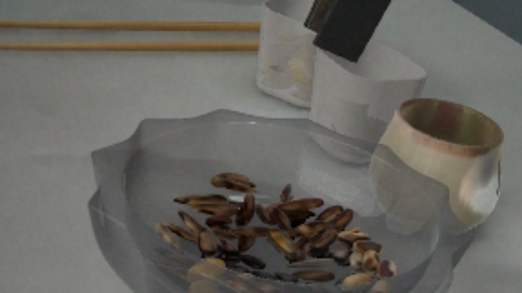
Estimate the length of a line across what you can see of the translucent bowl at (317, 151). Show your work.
Actual size ≈ 16.6 cm
Edge pixels: (89, 215), (461, 258)
Size in pixels = √((461 − 89)² + (258 − 215)²) = 374 px
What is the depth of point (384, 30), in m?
0.873
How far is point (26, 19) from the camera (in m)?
0.699
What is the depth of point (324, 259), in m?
0.488
